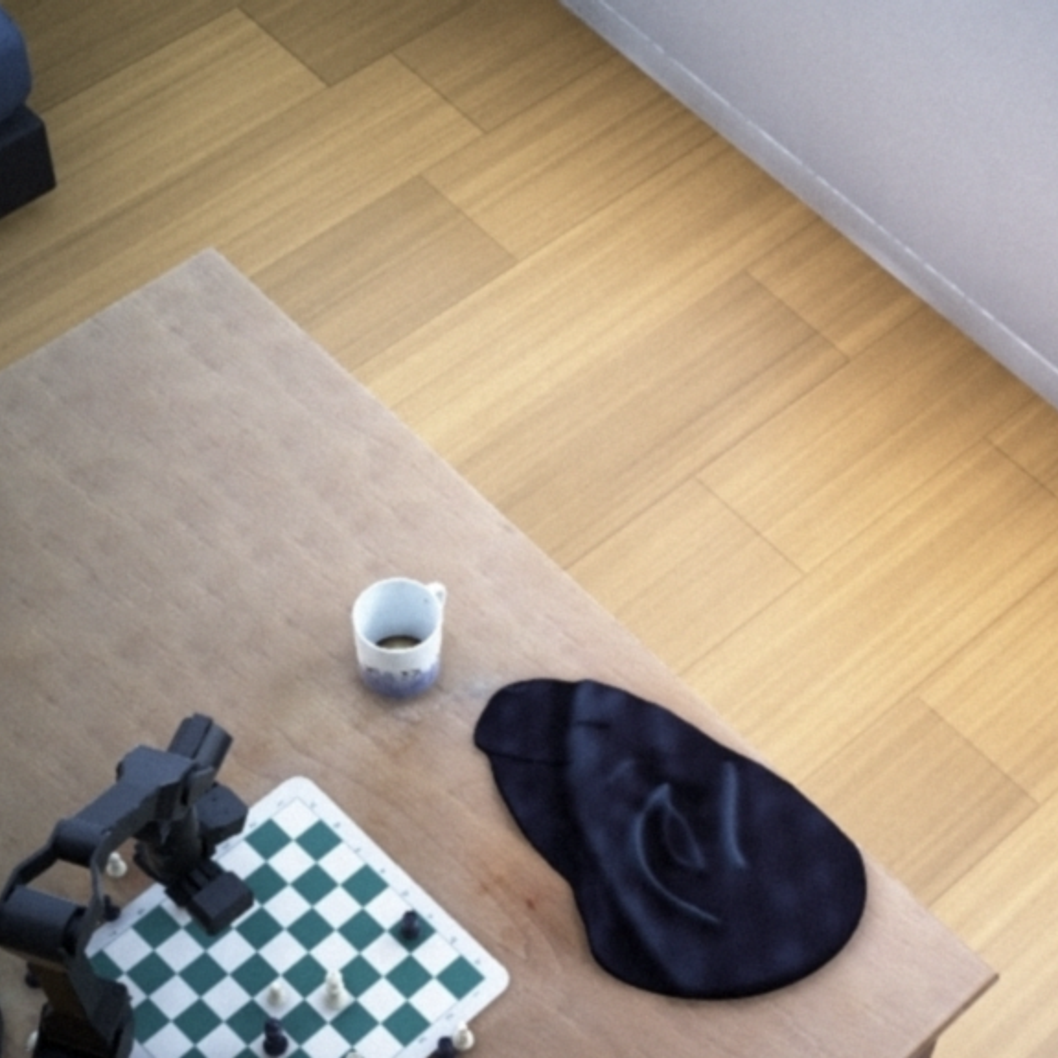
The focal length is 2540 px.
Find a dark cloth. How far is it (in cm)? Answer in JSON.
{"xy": [668, 834], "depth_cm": 284.3}
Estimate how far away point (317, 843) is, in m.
2.82
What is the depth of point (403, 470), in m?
3.12
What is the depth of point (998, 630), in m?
4.00
